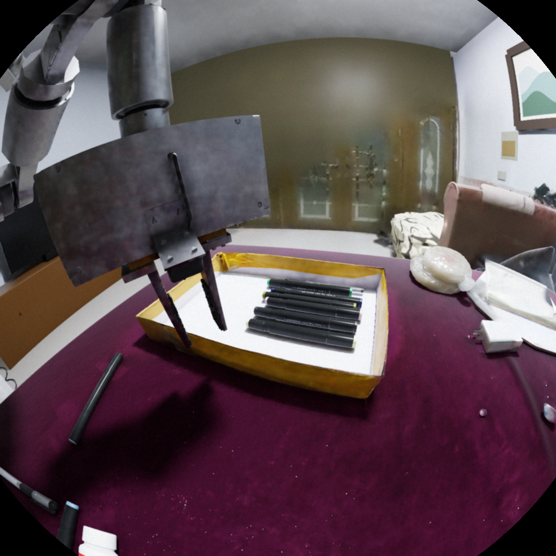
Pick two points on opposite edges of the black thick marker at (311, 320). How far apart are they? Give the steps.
Real size ≈ 12.1 cm
Edge pixels: (270, 314), (357, 327)
Size in pixels = √((357 - 270)² + (327 - 314)²) = 88 px
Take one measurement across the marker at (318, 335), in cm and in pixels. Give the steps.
Real size ≈ 12.1 cm
Edge pixels: (263, 326), (356, 342)
Size in pixels = √((356 - 263)² + (342 - 326)²) = 94 px
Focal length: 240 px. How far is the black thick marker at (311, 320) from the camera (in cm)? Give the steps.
Depth = focal length · real size / size in pixels = 240 · 12.1 / 88 = 33.0 cm
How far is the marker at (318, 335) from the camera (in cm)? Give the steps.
Depth = focal length · real size / size in pixels = 240 · 12.1 / 94 = 30.9 cm
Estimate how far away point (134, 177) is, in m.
0.121
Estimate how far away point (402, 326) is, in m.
0.302
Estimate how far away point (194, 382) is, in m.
0.241
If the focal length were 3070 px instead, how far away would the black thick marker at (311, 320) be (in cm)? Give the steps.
Depth = focal length · real size / size in pixels = 3070 · 12.1 / 88 = 422.1 cm
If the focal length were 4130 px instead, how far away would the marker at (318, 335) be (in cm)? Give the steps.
Depth = focal length · real size / size in pixels = 4130 · 12.1 / 94 = 531.6 cm
